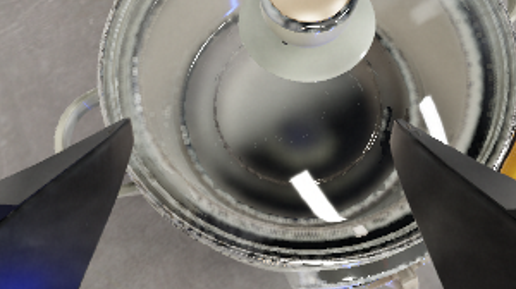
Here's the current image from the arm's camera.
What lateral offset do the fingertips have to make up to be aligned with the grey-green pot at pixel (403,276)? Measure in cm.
7.5 centimetres to the right

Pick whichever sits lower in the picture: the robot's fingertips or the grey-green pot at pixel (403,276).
the grey-green pot at pixel (403,276)

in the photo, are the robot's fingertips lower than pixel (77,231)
no

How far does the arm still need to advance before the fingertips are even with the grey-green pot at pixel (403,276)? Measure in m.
0.024 metres

